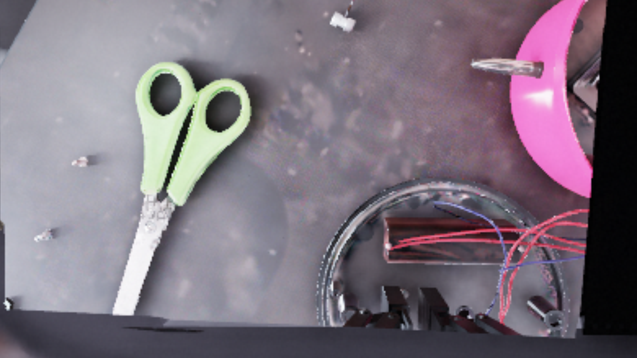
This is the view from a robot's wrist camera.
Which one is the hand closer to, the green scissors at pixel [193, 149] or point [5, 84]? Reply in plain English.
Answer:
Closest is the green scissors at pixel [193, 149].
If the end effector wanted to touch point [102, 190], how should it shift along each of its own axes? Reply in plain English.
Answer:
In the end effector's own frame, reaching point [102, 190] takes a move of 148 mm to the left, 49 mm up and 15 mm forward.
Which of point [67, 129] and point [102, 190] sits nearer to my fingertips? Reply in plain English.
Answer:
Pretty sure it's point [102, 190].
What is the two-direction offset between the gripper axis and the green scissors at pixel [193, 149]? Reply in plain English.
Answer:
Go 100 mm to the left and 70 mm up.
